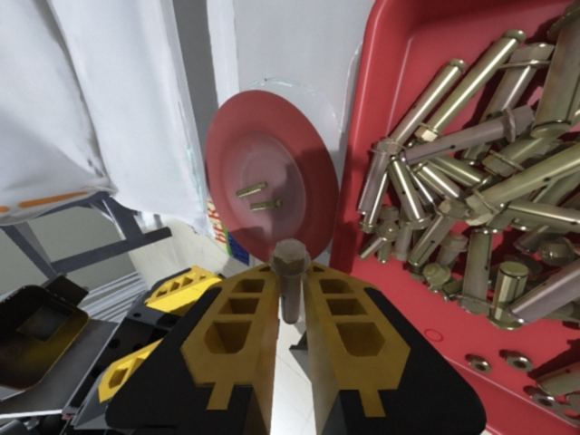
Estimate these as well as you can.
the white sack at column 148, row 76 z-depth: 18.5 cm
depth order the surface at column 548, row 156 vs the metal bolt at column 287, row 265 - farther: the surface at column 548, row 156
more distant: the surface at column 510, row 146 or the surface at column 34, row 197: the surface at column 34, row 197
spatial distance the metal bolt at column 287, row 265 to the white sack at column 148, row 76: 25.2 cm
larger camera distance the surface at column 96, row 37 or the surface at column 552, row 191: the surface at column 96, row 37
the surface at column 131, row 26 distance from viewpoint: 16.7 cm
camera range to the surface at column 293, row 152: 17.8 cm
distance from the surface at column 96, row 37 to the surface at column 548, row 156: 36.9 cm
